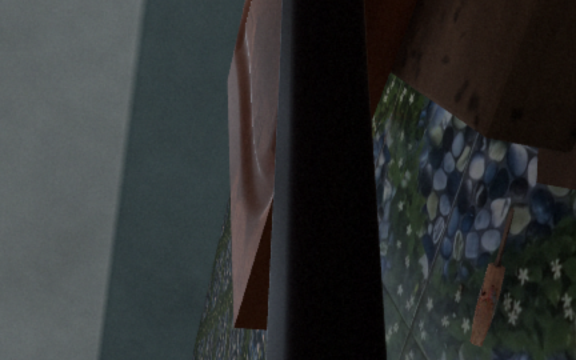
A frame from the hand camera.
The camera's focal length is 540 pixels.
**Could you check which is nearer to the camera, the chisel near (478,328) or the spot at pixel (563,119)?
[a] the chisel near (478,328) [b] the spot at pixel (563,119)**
b

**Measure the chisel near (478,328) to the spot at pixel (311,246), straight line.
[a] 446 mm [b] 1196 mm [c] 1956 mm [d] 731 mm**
d

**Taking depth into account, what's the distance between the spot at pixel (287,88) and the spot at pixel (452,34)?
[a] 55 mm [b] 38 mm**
b

